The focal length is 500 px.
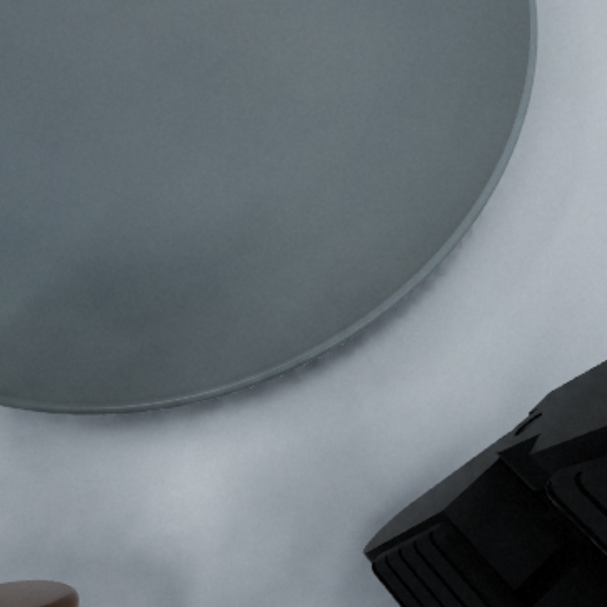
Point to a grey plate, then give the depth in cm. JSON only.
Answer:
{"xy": [110, 162], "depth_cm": 12.6}

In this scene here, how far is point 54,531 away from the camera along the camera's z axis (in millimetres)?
107

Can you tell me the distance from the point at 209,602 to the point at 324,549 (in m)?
0.028

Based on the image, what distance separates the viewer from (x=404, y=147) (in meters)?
0.126

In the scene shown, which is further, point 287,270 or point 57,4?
point 57,4

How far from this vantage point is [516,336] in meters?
0.124

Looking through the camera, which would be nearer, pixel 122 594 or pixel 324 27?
pixel 122 594

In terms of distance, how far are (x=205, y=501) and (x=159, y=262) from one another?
5.7cm

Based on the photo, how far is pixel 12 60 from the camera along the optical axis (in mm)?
133

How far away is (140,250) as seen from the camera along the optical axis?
0.120 metres

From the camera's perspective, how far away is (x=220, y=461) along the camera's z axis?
0.371 ft

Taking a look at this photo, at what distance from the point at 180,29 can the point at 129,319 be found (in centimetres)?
8.5

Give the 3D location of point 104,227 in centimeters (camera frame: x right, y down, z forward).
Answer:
(-5.1, -1.9, 12.2)

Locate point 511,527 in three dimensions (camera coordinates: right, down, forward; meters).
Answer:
(0.023, 0.025, 0.058)

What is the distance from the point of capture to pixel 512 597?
56 millimetres

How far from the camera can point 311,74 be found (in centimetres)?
13.5

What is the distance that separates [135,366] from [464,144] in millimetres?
91
